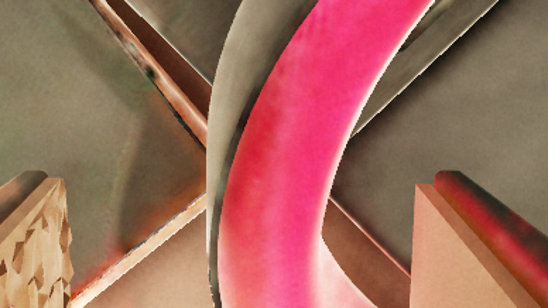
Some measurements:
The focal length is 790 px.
the spot at pixel (208, 218) z-depth	10.6cm.
depth of the spot at pixel (350, 122)	9.3cm.
viewer distance to the spot at pixel (310, 252)	10.3cm.
foreground pick, the spot at pixel (502, 84) vs the spot at pixel (240, 31)	The spot at pixel (240, 31).
the spot at pixel (540, 242) depth (from camera)	7.8cm.
the spot at pixel (30, 181) distance from viewpoint	10.0cm.
